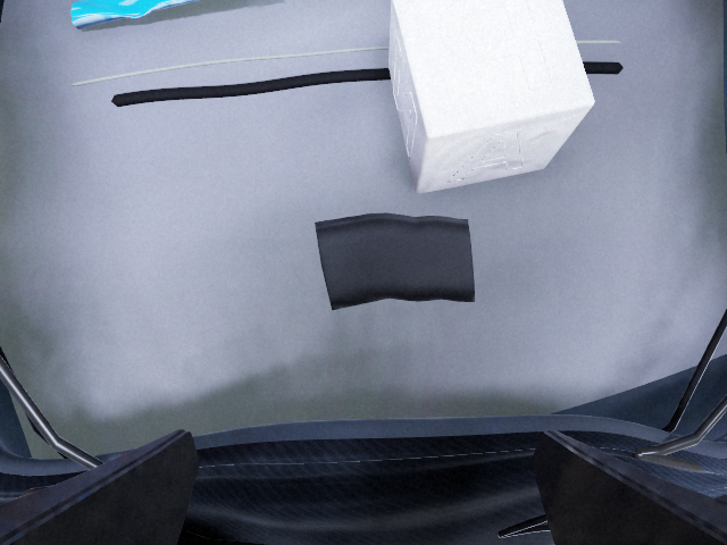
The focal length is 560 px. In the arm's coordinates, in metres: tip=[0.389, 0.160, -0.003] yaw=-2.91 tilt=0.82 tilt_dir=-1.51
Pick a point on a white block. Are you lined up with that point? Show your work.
White block: pixel (500, 92)
Going straight down, the gripper lands at: (349, 429)
Error right in the image ≈ 0.047 m
Error up in the image ≈ 0.098 m
Image right, in the arm's axes = (cos(yaw), sin(yaw)) = (cos(-2.91), sin(-2.91)) = (-0.973, -0.230)
Image up, in the arm's axes = (-sin(yaw), cos(yaw)) = (0.230, -0.973)
Move = error right × image right + error up × image up = 0.047 × (-0.973, -0.230) + 0.098 × (0.230, -0.973) = (-0.023, -0.106) m
New position = tip + move = (0.389, 0.160) + (-0.023, -0.106) = (0.366, 0.054) m
Distance to move = √((-0.023)² + (-0.106)²) = 0.108 m
Lined up (within 0.02 m)? 0.108 ≥ 0.02, so no
